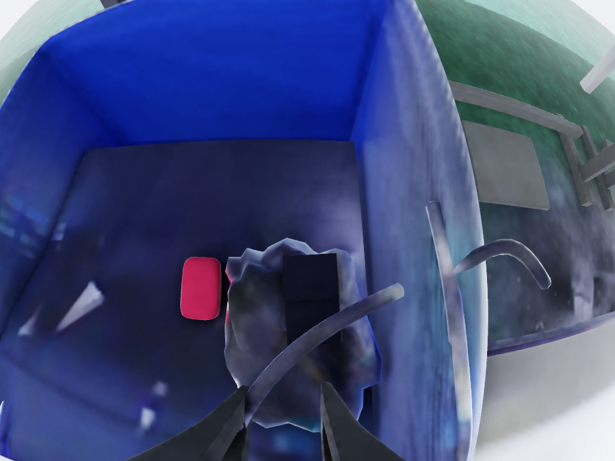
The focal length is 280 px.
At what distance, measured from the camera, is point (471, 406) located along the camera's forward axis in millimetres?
78

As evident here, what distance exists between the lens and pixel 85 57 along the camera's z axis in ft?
0.71

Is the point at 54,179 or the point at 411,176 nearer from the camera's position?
the point at 411,176

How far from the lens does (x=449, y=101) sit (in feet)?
0.39

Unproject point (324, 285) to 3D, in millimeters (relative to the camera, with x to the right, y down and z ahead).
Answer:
(8, 28, 138)

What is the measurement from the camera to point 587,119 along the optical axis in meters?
0.70

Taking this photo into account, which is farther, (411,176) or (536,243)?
(536,243)

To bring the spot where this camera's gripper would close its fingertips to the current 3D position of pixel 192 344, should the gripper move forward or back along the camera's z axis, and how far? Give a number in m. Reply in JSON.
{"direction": "forward", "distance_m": 0.096}

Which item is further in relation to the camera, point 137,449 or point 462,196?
point 137,449

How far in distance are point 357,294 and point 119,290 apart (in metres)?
0.21

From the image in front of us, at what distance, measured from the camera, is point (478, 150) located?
555 mm

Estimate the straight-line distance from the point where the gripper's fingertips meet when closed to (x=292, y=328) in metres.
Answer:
0.04

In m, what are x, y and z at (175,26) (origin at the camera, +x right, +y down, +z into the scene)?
(-0.136, -0.211, 0.208)

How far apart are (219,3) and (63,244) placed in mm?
318

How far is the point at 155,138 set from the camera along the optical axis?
40.1 cm

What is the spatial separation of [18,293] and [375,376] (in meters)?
0.38

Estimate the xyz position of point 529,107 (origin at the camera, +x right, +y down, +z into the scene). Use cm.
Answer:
(63.5, -35.1, 55.4)

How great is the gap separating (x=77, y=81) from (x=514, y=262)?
0.91 m

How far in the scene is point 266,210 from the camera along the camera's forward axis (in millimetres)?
253

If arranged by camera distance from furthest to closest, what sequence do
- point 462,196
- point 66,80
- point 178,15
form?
point 66,80
point 178,15
point 462,196

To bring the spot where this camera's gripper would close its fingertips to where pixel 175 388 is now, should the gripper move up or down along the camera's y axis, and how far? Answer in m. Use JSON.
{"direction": "down", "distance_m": 0.054}

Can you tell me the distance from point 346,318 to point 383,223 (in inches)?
4.24

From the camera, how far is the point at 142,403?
0.499ft

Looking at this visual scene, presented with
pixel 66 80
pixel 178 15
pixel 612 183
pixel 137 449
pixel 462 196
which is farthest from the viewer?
pixel 612 183

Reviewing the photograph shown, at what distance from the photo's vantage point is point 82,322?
189 mm

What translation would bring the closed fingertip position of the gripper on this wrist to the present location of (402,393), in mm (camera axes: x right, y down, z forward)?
(58, 23, 30)

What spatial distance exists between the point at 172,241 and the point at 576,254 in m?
0.97
